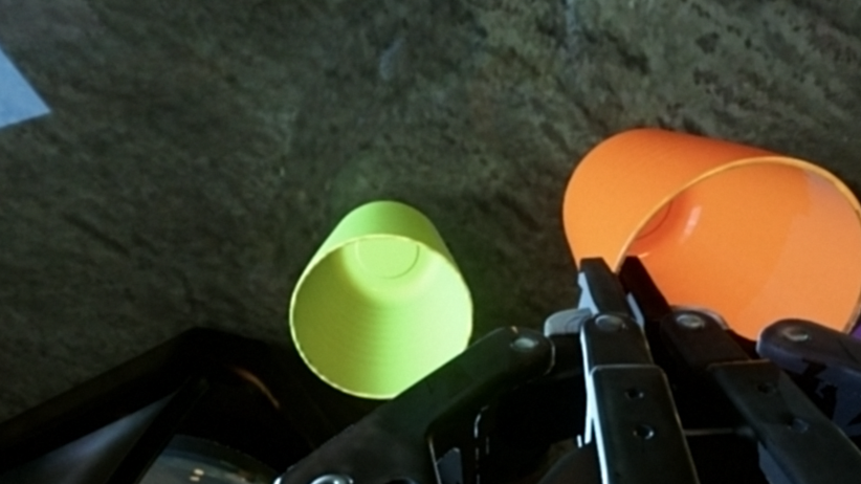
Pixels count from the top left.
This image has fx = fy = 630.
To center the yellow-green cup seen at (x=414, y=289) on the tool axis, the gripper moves 0.071 meters left and 0.074 meters down.
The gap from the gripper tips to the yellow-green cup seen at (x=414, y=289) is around 0.190 meters.
